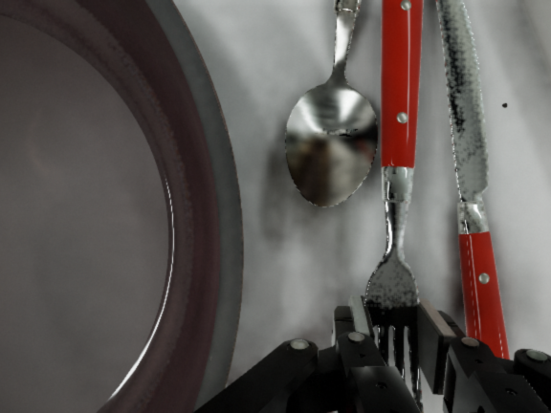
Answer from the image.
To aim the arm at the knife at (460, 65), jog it one inch to the right and four inches up.
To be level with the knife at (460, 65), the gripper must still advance one inch.
